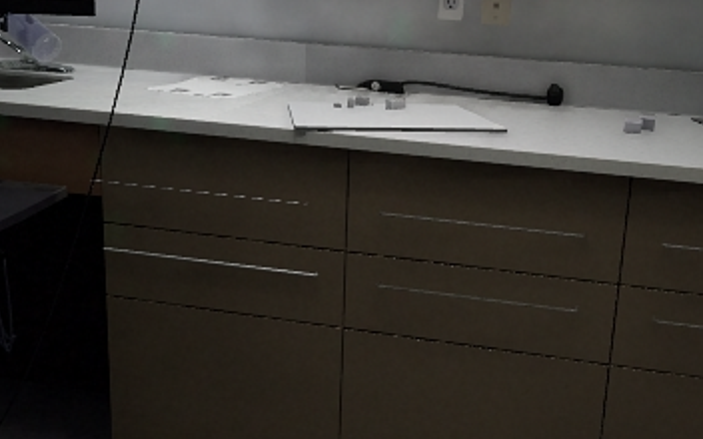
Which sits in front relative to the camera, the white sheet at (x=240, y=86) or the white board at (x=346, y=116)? the white board
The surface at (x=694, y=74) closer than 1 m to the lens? no
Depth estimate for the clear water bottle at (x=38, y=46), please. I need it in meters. 2.48 m
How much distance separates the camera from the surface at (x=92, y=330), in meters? 2.89 m
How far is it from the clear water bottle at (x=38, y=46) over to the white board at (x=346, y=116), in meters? 0.77 m
